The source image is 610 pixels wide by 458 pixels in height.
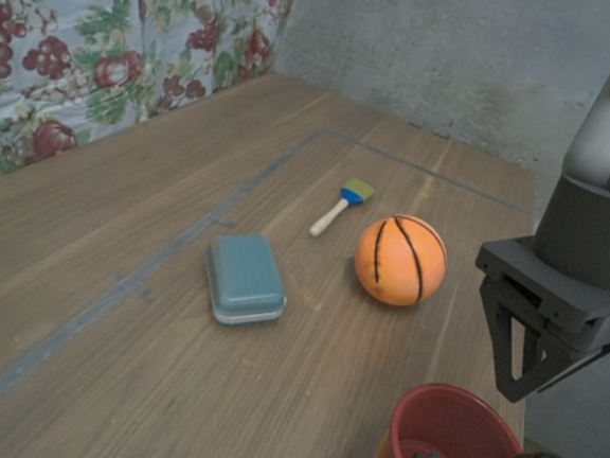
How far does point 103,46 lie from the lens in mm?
651

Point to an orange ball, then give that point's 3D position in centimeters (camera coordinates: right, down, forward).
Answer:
(414, 260), at (12.8, 3.6, 48.0)

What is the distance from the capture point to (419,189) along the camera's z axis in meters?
0.816

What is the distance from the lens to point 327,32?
1.070m

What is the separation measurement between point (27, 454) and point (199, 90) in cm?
76.5

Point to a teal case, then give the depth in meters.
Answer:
(241, 268), 0.482 meters

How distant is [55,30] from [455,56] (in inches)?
31.42

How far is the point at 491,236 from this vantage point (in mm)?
735

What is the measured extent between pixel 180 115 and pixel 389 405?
677 mm

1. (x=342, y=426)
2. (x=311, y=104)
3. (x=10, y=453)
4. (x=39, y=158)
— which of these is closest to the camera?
(x=10, y=453)

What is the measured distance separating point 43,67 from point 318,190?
44.3 cm

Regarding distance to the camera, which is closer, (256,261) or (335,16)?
(256,261)

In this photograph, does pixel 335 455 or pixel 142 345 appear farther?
pixel 142 345

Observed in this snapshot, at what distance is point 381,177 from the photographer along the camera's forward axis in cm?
82.1

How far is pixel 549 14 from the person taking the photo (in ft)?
2.755

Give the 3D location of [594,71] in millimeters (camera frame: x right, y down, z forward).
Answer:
(607, -329, 848)

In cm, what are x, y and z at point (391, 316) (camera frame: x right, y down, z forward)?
(11.3, 11.4, 53.9)

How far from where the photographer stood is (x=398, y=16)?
3.197 ft

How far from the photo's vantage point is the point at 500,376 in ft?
0.874
